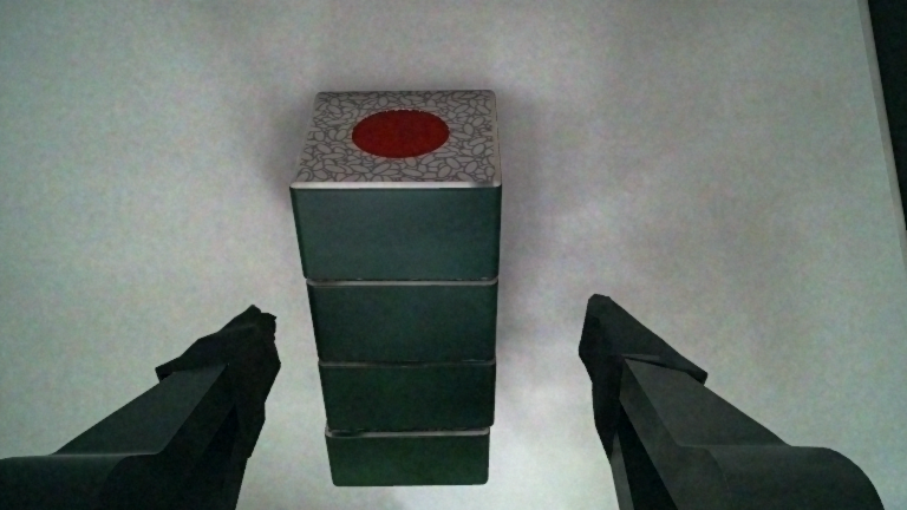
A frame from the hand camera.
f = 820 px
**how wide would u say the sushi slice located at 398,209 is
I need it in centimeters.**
3.7

